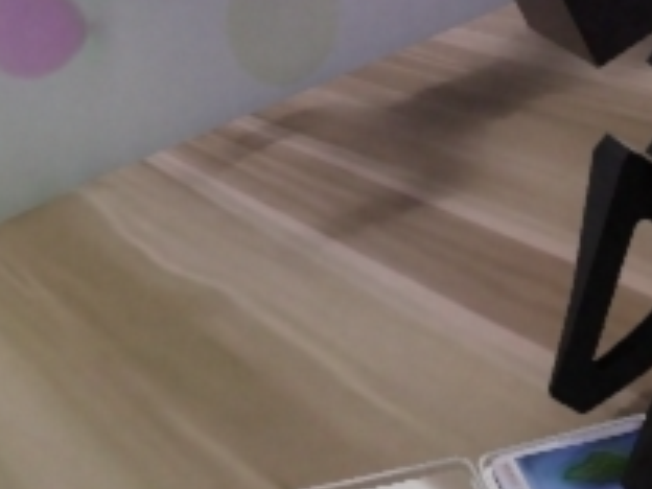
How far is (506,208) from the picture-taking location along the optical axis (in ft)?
1.54

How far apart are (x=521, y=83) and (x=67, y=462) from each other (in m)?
0.34

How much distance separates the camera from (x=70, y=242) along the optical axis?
506 millimetres

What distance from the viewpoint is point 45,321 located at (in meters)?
0.45

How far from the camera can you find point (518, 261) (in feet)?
1.41

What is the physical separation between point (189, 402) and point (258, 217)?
0.14 meters

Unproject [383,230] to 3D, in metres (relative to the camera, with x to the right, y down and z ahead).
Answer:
(0.025, -0.006, 0.469)

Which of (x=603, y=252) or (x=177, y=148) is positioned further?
(x=177, y=148)

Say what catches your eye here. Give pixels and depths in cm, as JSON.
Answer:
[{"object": "blue stamp", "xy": [534, 487], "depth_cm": 31.1}]

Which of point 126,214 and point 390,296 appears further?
point 126,214

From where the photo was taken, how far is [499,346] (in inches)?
15.11

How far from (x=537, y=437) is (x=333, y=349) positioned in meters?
0.09

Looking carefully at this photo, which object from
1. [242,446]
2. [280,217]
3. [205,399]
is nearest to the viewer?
[242,446]

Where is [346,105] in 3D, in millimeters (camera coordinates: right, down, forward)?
(11, -78, 599)

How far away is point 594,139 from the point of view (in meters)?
0.51

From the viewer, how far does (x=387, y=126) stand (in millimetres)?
564

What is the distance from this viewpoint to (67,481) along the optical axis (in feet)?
1.17

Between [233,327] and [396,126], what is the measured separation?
0.18 metres
